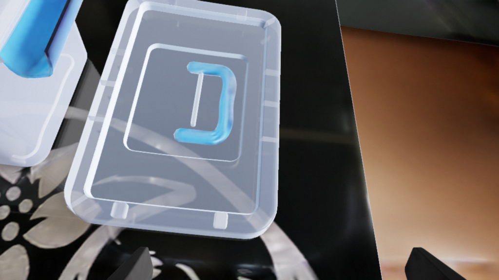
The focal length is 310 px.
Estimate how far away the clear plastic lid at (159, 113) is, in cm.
30.8
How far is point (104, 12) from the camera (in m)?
0.38
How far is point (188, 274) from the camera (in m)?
0.27
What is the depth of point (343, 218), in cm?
31.0
